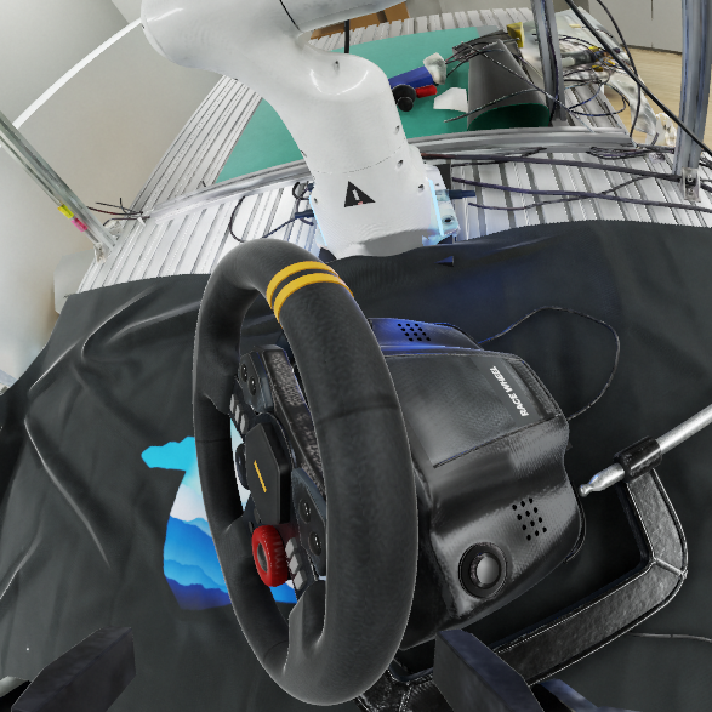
Operator: Judge whether the point at (584, 322) lies more than 0.26 meters away from the camera. True or false?
Robot: True.
Operator: What's the distance to the point at (406, 387) from the camera position? Roughly is fine.
Robot: Approx. 0.27 meters.
Operator: Would you say the point at (332, 696) lies more than 0.074 meters from where the camera is? True or false?
Robot: True.
Operator: Report the depth value at the point at (32, 535). Roughly is fine.
Robot: Approx. 0.47 meters.
